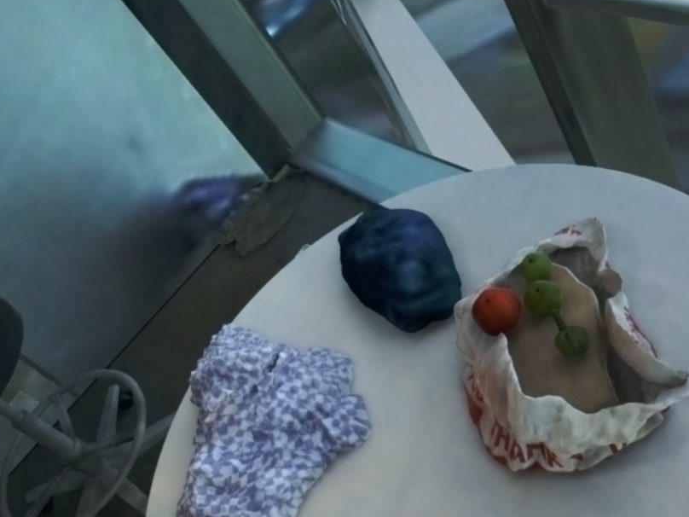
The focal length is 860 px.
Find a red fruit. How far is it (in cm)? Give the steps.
Position in the image: (502, 311)
Edge pixels: (471, 312), (521, 312)
Span in the image = 521 - 471 = 50 px
Physical span ≈ 6.4 cm
Depth = focal length · physical span / span in the image = 860 · 6.4 / 50 = 110.1 cm
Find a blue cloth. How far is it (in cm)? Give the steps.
Position in the image: (408, 293)
Edge pixels: (362, 303), (441, 233)
Span in the image = √((441 - 362)² + (303 - 233)²) = 106 px
Physical span ≈ 16.7 cm
Depth = focal length · physical span / span in the image = 860 · 16.7 / 106 = 135.5 cm
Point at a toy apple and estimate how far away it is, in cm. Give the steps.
Position in the image: (535, 295)
Edge pixels: (523, 299), (561, 299)
Span in the image = 561 - 523 = 38 px
Physical span ≈ 4.9 cm
Depth = focal length · physical span / span in the image = 860 · 4.9 / 38 = 110.9 cm
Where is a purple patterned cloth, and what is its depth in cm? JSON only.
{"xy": [243, 432], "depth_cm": 133.1}
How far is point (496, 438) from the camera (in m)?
1.118
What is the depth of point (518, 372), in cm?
111.3
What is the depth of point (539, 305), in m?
1.110
